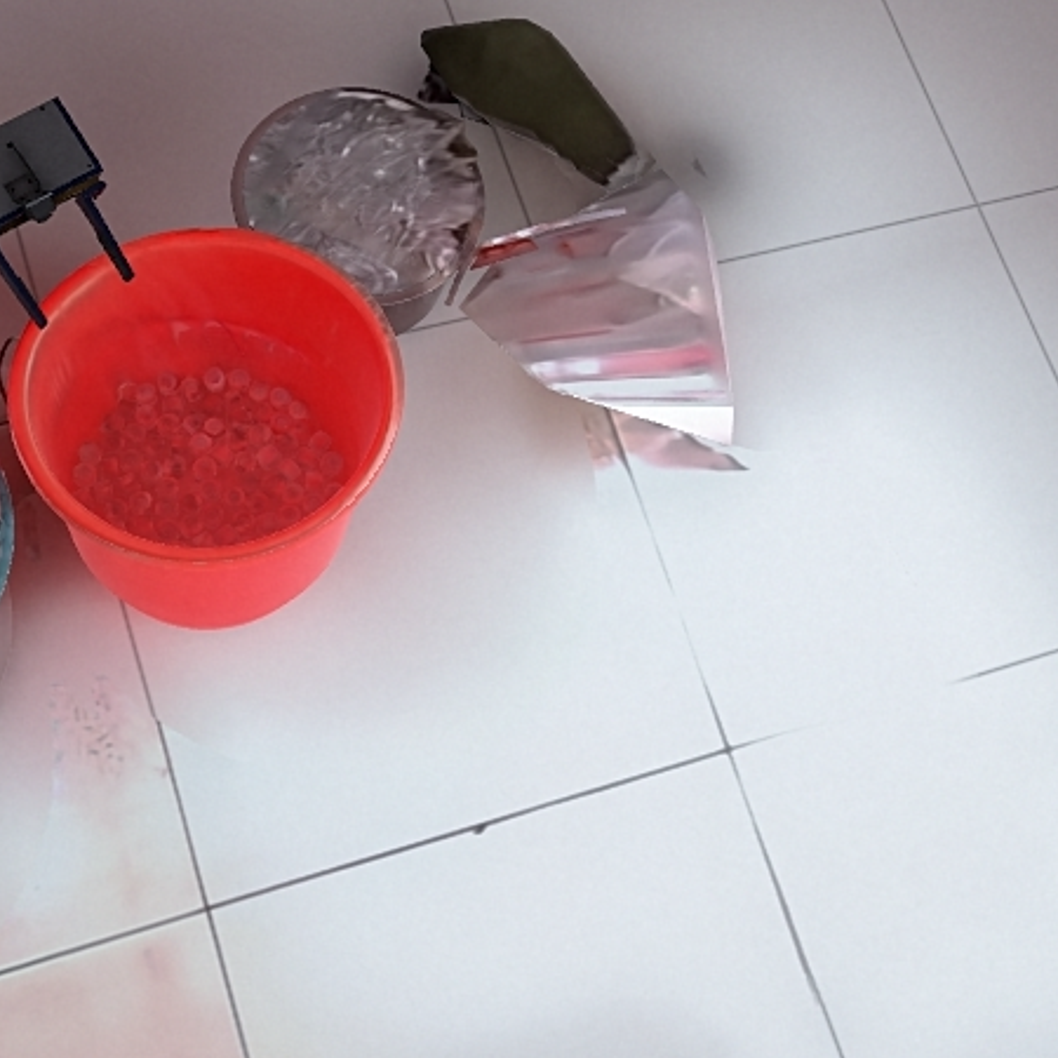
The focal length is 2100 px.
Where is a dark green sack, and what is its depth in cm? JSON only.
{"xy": [530, 90], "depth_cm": 258.6}
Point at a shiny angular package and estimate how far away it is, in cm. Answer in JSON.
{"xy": [652, 323], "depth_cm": 247.9}
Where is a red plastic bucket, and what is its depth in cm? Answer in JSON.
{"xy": [175, 443], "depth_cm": 226.4}
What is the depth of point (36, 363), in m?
2.099
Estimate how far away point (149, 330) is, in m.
2.281
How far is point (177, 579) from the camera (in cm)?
211.9
